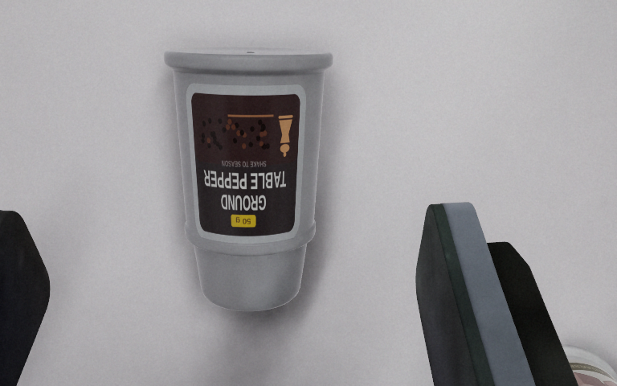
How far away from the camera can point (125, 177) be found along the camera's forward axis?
0.619 feet

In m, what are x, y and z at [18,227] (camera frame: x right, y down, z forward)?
(-0.045, 0.005, 0.095)

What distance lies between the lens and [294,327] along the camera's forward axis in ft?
0.644

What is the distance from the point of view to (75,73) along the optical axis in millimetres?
184

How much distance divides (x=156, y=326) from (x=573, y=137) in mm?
145

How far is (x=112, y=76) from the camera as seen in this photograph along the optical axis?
0.604 feet

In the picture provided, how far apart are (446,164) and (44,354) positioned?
14.3cm

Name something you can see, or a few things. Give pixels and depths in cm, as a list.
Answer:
- pepper shaker (250,96): 14.4 cm

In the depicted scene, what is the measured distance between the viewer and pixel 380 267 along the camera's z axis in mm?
193

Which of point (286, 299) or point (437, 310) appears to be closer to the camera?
point (437, 310)

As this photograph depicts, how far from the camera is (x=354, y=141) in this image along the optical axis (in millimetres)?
187

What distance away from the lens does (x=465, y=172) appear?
189mm

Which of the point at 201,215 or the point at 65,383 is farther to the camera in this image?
the point at 65,383

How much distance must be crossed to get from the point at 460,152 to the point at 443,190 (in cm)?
1.3

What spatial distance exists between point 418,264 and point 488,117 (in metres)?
0.096

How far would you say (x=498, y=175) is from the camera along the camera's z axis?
18.9 cm

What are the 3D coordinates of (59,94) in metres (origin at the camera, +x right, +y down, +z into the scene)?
(-0.076, -0.030, 0.185)

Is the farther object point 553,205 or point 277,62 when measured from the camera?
point 553,205
